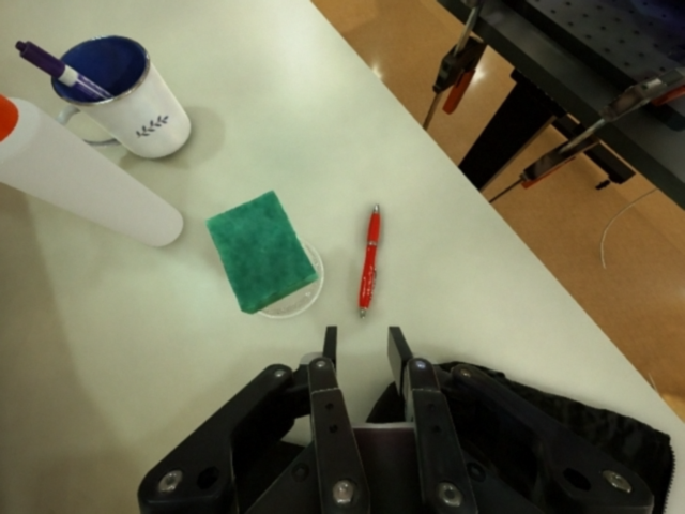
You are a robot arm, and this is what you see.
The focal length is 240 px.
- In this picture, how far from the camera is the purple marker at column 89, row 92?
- 0.263 m
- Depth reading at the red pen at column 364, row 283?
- 0.267 m
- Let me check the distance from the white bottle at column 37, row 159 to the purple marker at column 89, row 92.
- 0.176 m
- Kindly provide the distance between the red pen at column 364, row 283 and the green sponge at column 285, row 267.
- 0.111 m
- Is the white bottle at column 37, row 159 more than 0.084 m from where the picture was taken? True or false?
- true
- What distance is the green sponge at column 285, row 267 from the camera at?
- 0.181 m
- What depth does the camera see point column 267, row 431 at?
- 0.105 m
